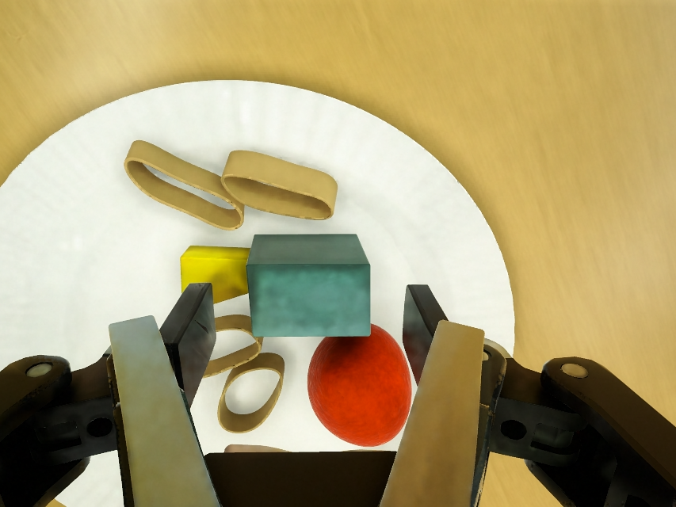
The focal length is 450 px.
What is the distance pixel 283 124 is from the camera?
157 mm

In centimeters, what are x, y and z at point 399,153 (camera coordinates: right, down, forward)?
(2.1, -3.5, 16.0)

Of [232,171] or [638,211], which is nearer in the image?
[232,171]

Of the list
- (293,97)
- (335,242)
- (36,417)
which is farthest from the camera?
(335,242)

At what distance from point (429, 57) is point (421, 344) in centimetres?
10.3

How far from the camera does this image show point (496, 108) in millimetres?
169

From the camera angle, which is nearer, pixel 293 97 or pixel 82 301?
pixel 293 97

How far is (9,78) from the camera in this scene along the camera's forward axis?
0.518ft

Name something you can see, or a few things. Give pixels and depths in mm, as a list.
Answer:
- teal block (319, 283): 152 mm
- rubber band (219, 221): 169 mm
- red egg-shaped toy (361, 412): 159 mm

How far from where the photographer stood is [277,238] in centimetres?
17.5

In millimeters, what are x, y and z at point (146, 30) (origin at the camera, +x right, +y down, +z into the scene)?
(-67, -78, 155)

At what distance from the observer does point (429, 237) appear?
0.573 ft

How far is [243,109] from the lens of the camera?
152 mm

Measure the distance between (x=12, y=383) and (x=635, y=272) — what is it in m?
0.220

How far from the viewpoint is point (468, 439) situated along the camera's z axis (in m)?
0.068

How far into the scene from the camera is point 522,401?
0.097 metres

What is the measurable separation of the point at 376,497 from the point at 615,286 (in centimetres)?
17.2

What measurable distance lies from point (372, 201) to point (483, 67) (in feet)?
0.202
